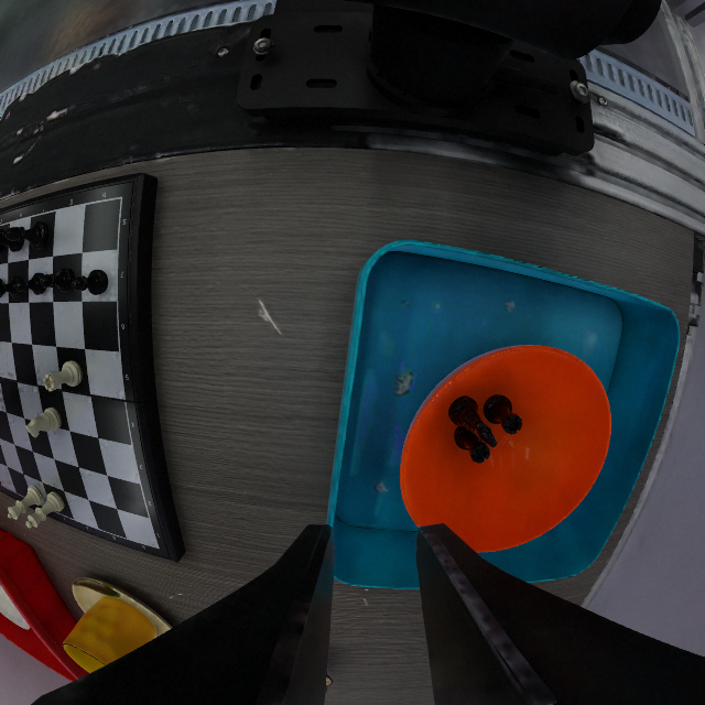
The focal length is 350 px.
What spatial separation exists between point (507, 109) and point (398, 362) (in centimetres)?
15.6

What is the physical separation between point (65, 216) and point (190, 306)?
4.59 inches

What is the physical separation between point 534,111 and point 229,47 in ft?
0.626

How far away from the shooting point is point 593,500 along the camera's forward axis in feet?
0.623

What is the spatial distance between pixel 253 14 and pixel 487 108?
0.173m

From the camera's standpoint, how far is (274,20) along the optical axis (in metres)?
0.130

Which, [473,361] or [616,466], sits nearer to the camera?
[473,361]

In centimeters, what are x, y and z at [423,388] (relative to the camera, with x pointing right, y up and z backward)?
(4.1, -2.1, -20.1)

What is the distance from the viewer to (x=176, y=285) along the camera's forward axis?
0.194 meters

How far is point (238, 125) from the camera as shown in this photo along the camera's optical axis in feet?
0.558

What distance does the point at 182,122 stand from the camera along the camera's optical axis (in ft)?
0.554

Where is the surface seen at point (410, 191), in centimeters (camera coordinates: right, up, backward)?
(3.3, 9.1, -18.1)

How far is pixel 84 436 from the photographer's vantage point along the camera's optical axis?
199 millimetres

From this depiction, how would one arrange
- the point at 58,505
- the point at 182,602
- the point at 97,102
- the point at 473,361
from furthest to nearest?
the point at 182,602 > the point at 58,505 > the point at 97,102 > the point at 473,361

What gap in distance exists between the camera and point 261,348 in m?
0.201

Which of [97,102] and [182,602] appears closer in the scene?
[97,102]

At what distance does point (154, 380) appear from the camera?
0.673ft
